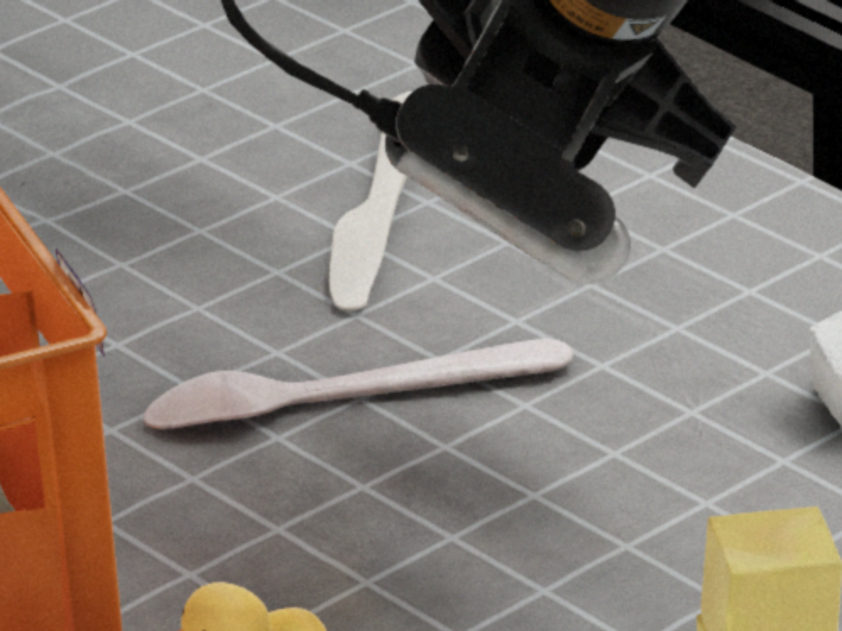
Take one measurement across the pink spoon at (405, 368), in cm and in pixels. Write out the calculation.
True size ≈ 15.6 cm
Edge pixels: (148, 406), (569, 345)
Size in pixels = √((569 − 148)² + (406 − 345)²) = 425 px
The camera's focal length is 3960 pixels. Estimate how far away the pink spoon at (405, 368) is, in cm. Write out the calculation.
Distance = focal length × true size ÷ size in pixels = 3960 × 15.6 ÷ 425 = 145.4 cm
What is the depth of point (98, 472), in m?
1.264
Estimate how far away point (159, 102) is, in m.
1.650
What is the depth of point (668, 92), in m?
1.381
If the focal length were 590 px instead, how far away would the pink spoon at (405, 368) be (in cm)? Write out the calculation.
Distance = focal length × true size ÷ size in pixels = 590 × 15.6 ÷ 425 = 21.7 cm
